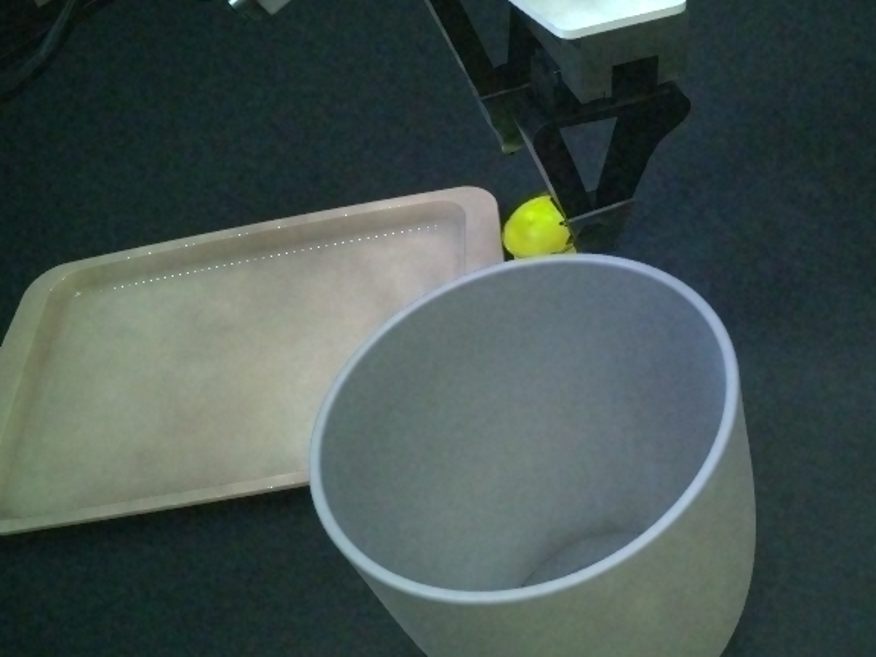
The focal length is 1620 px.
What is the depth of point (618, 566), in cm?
40.7
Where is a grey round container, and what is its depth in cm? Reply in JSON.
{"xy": [577, 377], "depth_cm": 52.0}
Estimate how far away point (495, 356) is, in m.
0.511
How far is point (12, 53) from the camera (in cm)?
86.1
